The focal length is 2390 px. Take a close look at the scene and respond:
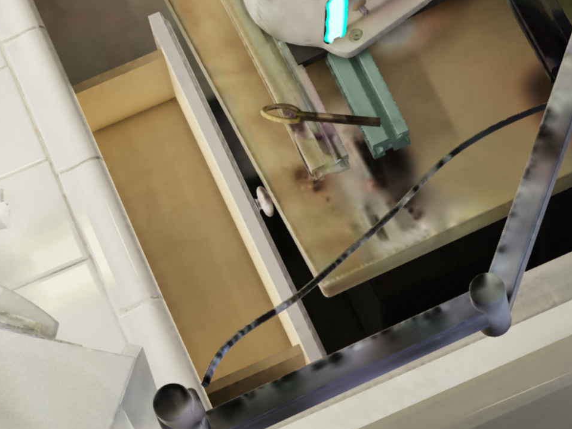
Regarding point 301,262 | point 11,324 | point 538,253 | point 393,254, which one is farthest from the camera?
point 301,262

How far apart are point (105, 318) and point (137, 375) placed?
0.227 metres

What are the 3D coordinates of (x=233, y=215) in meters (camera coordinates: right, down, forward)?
(-0.052, 0.001, 2.399)

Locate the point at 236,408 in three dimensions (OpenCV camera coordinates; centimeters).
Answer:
(-3.5, 14.0, 172.2)

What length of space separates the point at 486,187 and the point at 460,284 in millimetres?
430

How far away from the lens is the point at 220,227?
242.1 centimetres

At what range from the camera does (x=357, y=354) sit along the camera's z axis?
1726mm

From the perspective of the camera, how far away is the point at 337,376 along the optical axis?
172.1 cm

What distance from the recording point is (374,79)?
94.26 inches

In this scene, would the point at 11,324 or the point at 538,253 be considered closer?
the point at 11,324

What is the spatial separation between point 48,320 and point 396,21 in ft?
1.927

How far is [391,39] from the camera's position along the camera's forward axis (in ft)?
8.035

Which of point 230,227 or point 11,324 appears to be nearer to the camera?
point 11,324

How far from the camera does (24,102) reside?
2.300 meters

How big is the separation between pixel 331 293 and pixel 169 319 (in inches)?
9.11

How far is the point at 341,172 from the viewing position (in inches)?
94.21

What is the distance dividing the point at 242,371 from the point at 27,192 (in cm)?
26.4

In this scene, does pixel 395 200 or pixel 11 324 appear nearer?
pixel 11 324

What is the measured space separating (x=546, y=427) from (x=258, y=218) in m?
0.344

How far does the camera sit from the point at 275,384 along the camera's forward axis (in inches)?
67.91

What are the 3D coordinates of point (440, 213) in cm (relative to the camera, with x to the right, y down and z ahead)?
(15.3, -0.1, 236.6)

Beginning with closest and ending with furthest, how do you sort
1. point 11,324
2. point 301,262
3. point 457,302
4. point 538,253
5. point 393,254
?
point 457,302, point 11,324, point 393,254, point 538,253, point 301,262

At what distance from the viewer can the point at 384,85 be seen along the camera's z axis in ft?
7.843
